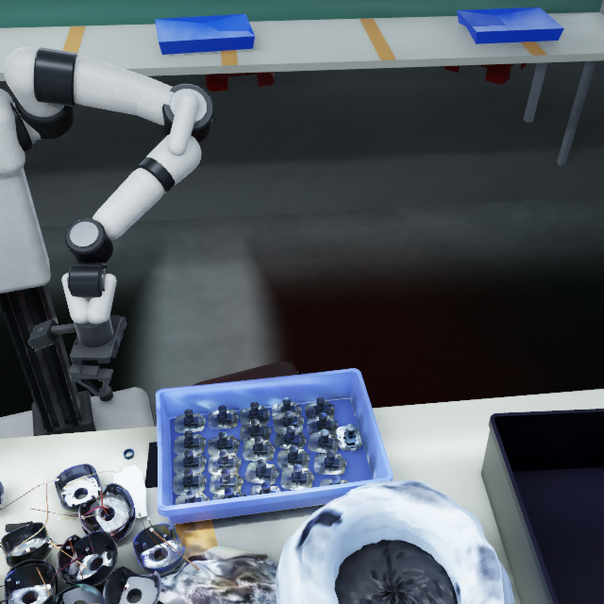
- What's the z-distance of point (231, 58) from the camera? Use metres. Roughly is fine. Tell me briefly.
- Roughly 2.7 meters.
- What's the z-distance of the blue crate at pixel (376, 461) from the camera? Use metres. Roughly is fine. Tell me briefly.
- Roughly 1.2 meters.
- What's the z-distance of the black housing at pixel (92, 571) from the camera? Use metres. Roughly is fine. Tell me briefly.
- Roughly 1.1 meters.
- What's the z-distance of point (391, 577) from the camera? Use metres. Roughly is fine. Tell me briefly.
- Roughly 1.1 meters.
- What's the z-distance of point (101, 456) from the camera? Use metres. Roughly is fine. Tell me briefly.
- Roughly 1.3 meters.
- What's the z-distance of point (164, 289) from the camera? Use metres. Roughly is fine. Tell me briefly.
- Roughly 2.8 meters.
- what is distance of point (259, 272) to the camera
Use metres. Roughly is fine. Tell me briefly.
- Depth: 2.9 meters.
